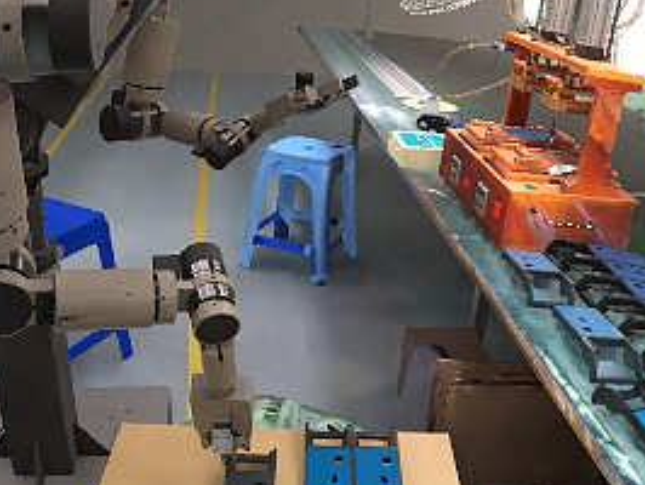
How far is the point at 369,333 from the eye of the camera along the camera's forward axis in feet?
8.266

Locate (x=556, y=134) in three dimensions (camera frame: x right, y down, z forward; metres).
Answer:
(0.506, -0.247, 1.611)

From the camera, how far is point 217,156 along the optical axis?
1.434 meters

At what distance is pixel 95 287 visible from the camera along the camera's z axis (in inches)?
32.55

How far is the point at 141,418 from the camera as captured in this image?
1.520 metres

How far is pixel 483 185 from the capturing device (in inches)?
56.18

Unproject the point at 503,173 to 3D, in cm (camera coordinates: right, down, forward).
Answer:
(32.5, -13.0, 135.7)

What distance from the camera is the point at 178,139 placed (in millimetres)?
1546

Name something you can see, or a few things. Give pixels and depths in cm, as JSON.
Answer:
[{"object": "blue plastic stool", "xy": [297, 163], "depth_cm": 274.6}, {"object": "orange press machine", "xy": [495, 168], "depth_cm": 139.5}]

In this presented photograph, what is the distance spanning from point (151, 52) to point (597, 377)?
1.054 meters

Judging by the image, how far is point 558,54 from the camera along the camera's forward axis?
133.7cm

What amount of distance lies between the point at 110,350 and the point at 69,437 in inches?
40.56

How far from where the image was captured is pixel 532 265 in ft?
4.025
